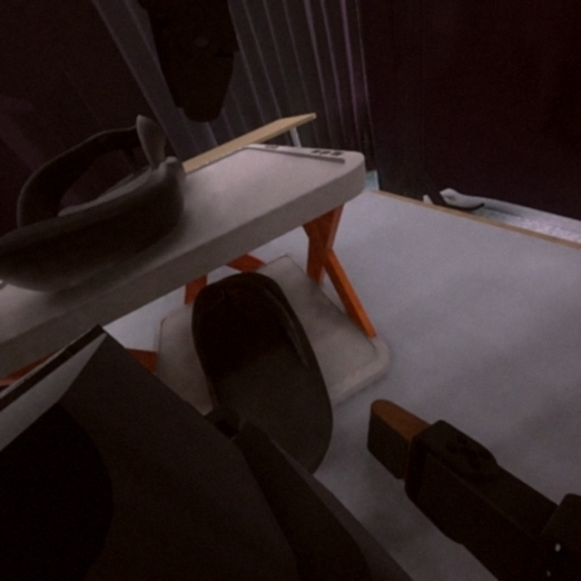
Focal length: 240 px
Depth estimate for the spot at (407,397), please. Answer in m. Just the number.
0.195

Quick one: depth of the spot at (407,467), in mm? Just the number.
114

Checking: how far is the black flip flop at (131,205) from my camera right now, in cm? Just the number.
9.9

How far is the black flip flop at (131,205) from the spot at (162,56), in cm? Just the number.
5.3

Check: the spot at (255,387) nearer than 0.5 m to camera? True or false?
True

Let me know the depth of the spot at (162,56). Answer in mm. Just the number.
68

